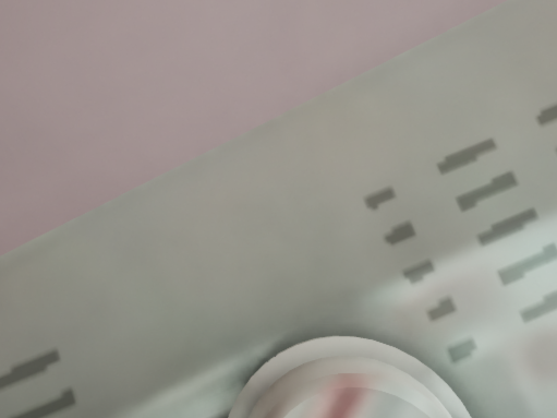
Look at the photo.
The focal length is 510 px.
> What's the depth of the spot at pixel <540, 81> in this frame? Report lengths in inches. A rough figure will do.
6 inches
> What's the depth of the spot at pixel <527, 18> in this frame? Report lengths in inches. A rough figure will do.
7 inches
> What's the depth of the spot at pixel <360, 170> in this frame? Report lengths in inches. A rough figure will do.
6 inches
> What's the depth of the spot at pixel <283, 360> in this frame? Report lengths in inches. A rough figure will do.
5 inches
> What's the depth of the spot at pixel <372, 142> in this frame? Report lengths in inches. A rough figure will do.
6 inches
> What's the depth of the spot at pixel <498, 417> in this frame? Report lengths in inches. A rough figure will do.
6 inches
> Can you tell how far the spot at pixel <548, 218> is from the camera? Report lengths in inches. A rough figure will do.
6 inches
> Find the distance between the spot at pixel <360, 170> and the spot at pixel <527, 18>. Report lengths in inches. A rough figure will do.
3 inches
